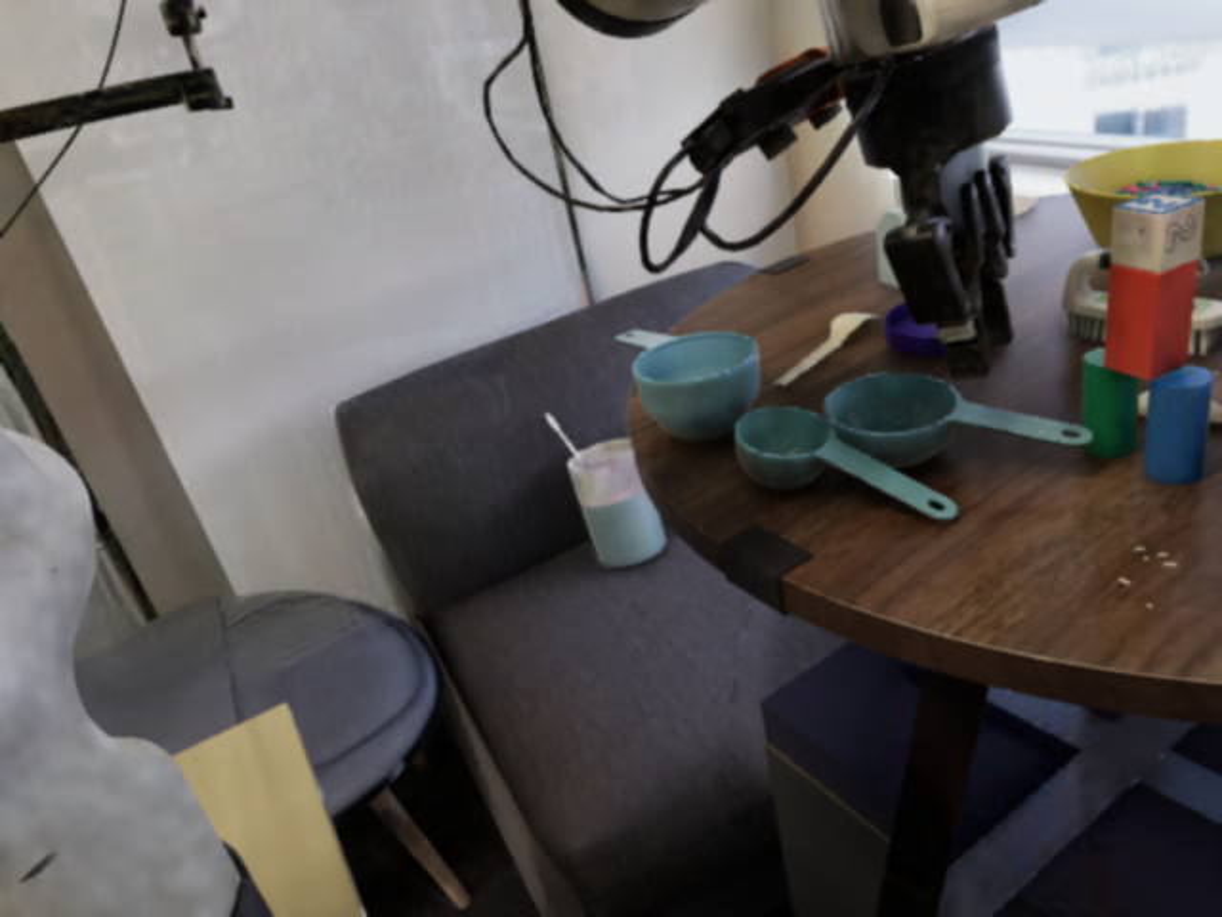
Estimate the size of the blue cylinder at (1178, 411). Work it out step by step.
Actual size ≈ 6.5 cm
Edges: (1170, 484), (1183, 367)
Size in pixels = √((1183 - 1170)² + (484 - 367)²) = 118 px
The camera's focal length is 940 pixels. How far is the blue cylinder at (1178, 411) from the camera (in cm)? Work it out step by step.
Distance from the camera = focal length · actual size / size in pixels = 940 · 6.5 / 118 = 51.8 cm
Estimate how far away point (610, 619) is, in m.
1.605
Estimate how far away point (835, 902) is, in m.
1.085
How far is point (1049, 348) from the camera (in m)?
0.699
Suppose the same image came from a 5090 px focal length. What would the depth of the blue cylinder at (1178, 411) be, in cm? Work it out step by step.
Distance from the camera = focal length · actual size / size in pixels = 5090 · 6.5 / 118 = 280.4 cm
